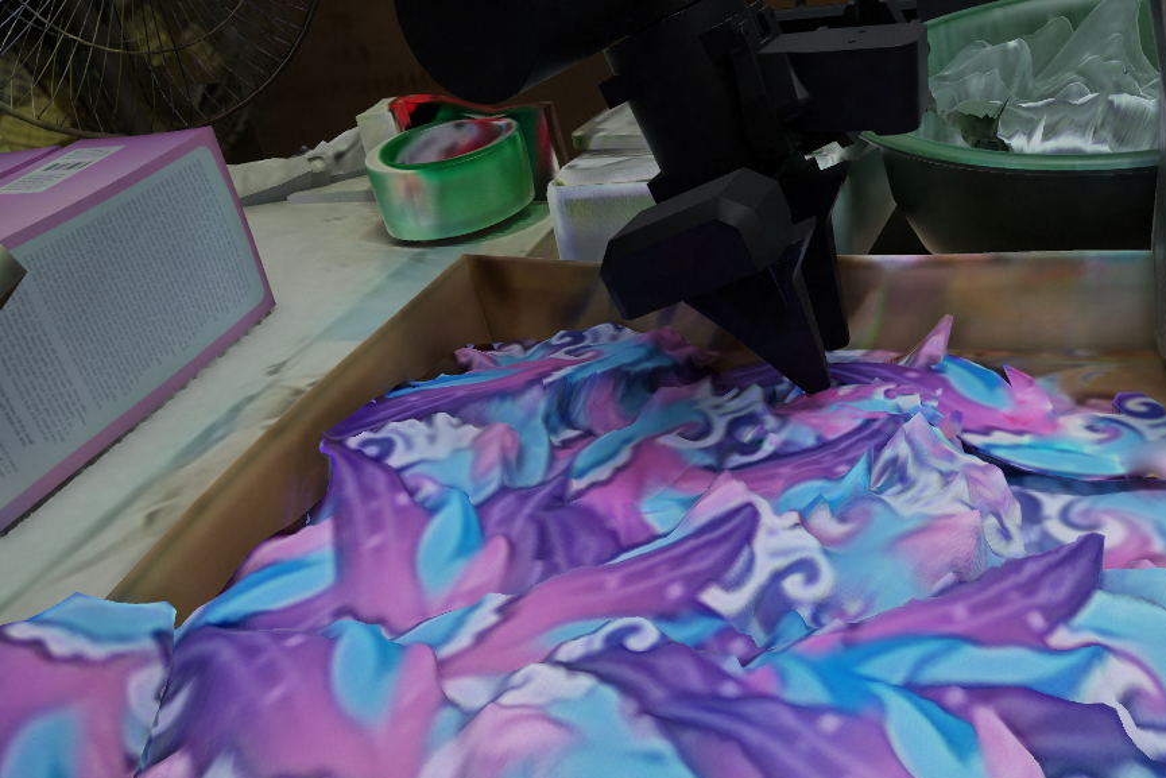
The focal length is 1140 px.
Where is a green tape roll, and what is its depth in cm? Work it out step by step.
Pixel: (454, 163)
Edge pixels: (368, 177), (563, 142)
Span in the image = √((563 − 368)² + (177 − 142)²) = 198 px
Actual span ≈ 13.6 cm
Distance = focal length × actual span ÷ span in the image = 1140 × 13.6 ÷ 198 = 78.3 cm
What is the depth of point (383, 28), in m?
1.630
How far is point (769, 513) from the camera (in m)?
0.392
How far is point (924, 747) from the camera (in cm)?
28.8
